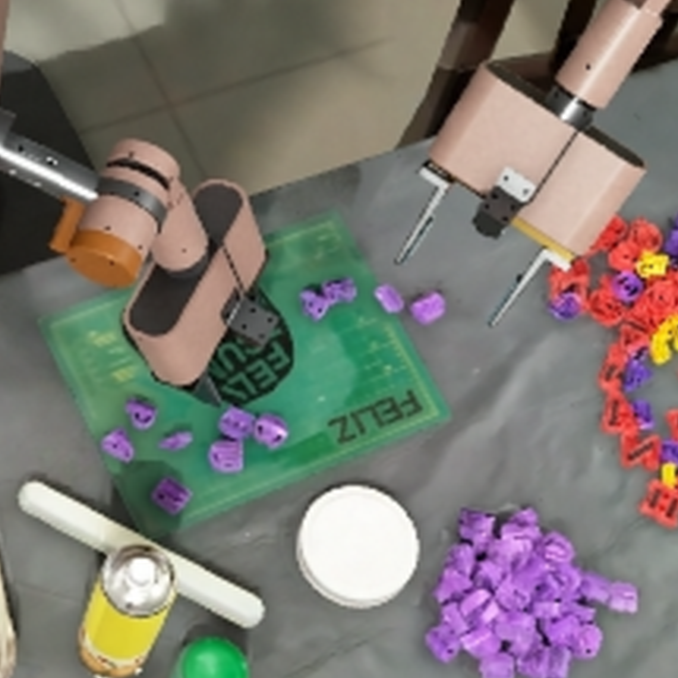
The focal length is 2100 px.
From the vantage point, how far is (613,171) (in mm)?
1586

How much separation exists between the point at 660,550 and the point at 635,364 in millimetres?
172

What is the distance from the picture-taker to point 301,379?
1.841 meters

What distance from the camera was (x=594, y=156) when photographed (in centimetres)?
158.7

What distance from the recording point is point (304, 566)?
1760 mm

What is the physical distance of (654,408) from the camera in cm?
190.9

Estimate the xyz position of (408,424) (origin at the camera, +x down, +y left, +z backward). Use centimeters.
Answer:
(7.4, -6.0, -184.6)

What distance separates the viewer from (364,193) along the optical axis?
76.39 inches

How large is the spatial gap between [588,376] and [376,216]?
239 mm

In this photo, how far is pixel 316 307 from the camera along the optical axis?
6.110ft

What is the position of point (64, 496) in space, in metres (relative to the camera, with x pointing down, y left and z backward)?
(0.130, 0.226, -1.726)

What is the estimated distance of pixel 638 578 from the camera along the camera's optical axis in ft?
6.014

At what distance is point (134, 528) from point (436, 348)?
12.89 inches

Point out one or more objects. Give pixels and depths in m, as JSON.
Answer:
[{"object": "white round lid", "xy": [348, 550], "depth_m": 1.766}, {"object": "green cutting mat", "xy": [320, 392], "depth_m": 1.840}]

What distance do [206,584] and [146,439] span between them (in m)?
0.145
